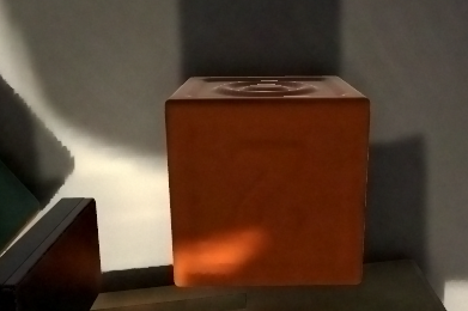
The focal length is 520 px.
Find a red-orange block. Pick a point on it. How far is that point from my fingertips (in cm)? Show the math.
Where the fingertips would meet: pixel (296, 219), depth ≈ 12.2 cm
Red-orange block: pixel (303, 146), depth ≈ 13.7 cm
Forward = object depth − fingertip depth = 13.7 − 12.2 = 1.5 cm
Right of the fingertips ≈ 0.3 cm
Down from the fingertips ≈ -1.7 cm
Total distance = √(forward² + right² + down²) = √(1.5² + 0.3² + (-1.7)²) = 2.3 cm
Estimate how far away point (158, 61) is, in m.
0.183
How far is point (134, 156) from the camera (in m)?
0.192
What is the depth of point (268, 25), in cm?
18.0
